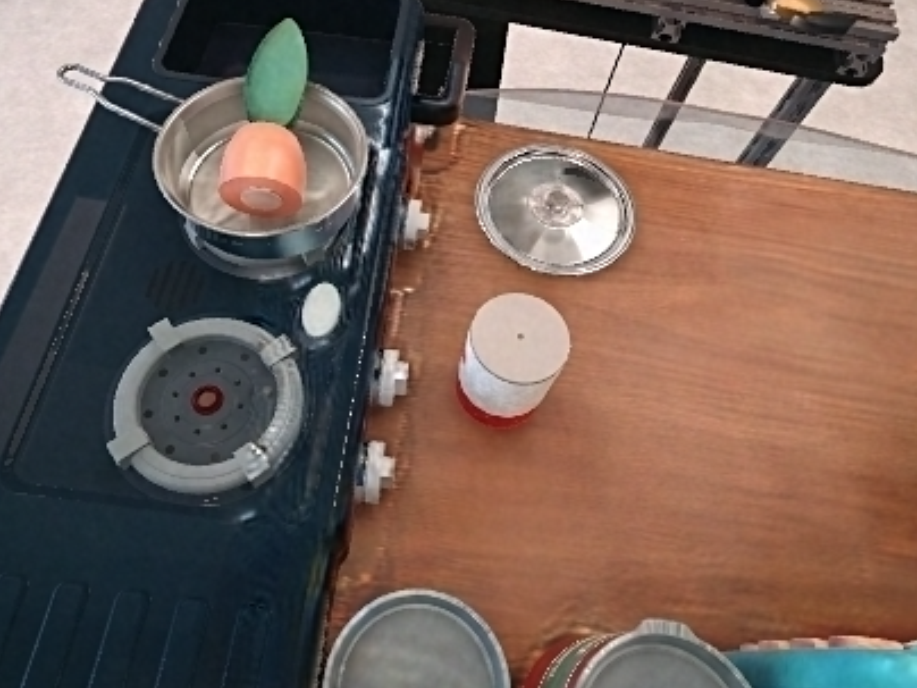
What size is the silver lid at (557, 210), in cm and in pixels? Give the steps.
Physical size ≈ 9.8 cm
Opposite edges: (478, 184), (633, 235)
Size in the image = √((633 − 478)² + (235 − 184)²) = 163 px
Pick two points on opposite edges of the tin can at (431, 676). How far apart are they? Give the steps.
Physical size ≈ 6.6 cm
Opposite edges: (324, 676), (508, 676)
Size in the image = 508 − 324 = 184 px
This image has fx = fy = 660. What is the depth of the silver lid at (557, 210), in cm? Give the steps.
Distance = focal length × physical size / size in the image = 660 × 9.8 / 163 = 39.7 cm
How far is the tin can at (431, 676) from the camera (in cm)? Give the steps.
Distance = focal length × physical size / size in the image = 660 × 6.6 / 184 = 23.7 cm
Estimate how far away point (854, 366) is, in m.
0.367
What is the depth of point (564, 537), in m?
0.315
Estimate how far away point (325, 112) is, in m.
0.332
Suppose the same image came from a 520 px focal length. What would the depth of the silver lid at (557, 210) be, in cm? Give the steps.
Distance = focal length × physical size / size in the image = 520 × 9.8 / 163 = 31.3 cm
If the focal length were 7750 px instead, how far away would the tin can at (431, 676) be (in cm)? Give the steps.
Distance = focal length × physical size / size in the image = 7750 × 6.6 / 184 = 278.0 cm
